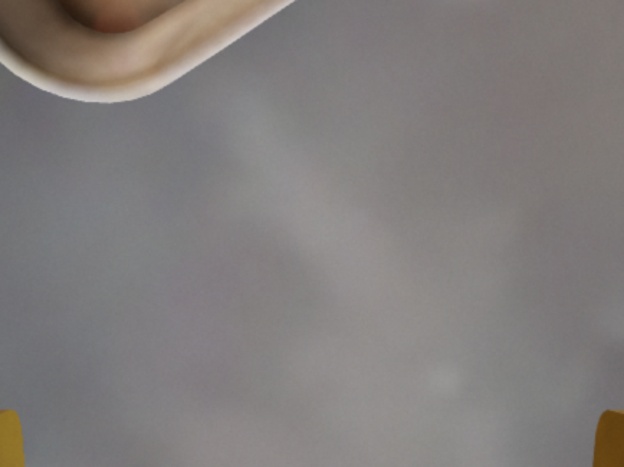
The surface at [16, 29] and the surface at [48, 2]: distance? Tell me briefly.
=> Best guess: 0.027 m.
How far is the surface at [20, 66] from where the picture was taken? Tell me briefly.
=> The camera is 0.137 m from the surface at [20, 66].
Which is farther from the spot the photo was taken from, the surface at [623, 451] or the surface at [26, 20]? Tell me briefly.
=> The surface at [26, 20], by depth.
